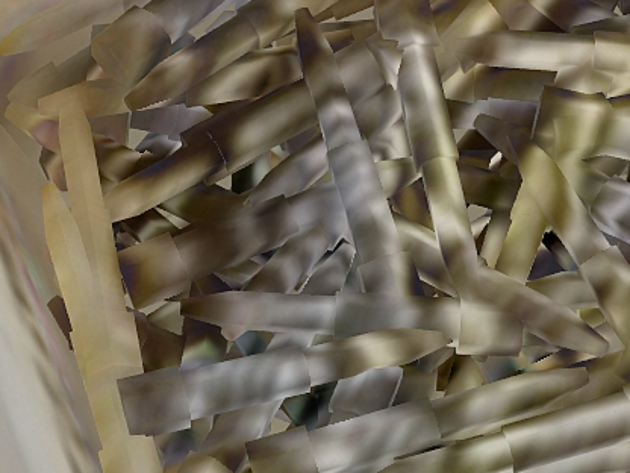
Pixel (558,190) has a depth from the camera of 24.7 cm.
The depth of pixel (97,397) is 23.8 cm.
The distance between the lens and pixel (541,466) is 24.0 cm.
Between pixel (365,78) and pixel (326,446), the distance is 3.9 cm.
